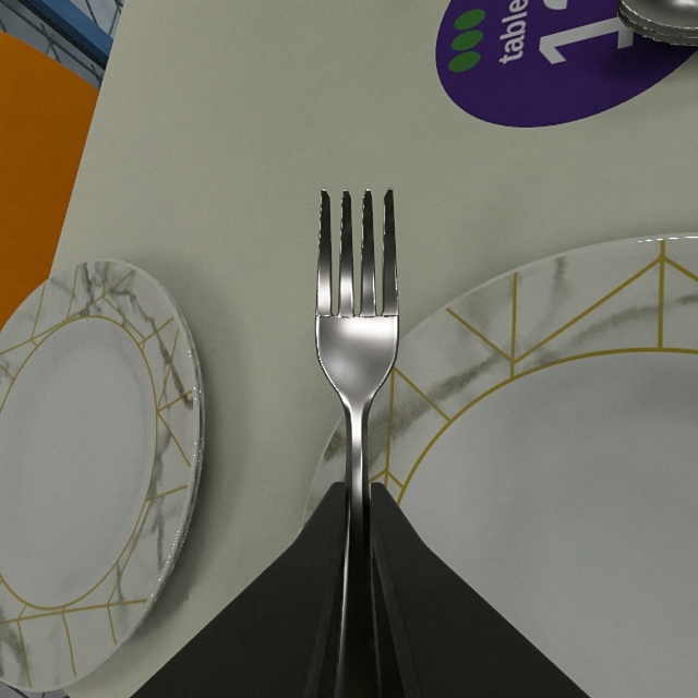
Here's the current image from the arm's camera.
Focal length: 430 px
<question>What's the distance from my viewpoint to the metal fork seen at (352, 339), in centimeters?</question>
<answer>Around 12.9 cm.</answer>
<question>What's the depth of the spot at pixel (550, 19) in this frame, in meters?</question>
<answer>Close to 0.201 m.</answer>
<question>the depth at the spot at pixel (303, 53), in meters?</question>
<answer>Around 0.276 m.</answer>
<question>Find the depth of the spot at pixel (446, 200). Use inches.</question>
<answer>Close to 8.1 in.</answer>
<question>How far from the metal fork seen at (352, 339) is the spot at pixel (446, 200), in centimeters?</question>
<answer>Straight line: 11.3 cm.</answer>
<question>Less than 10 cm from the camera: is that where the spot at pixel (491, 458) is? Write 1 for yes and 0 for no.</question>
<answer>0</answer>
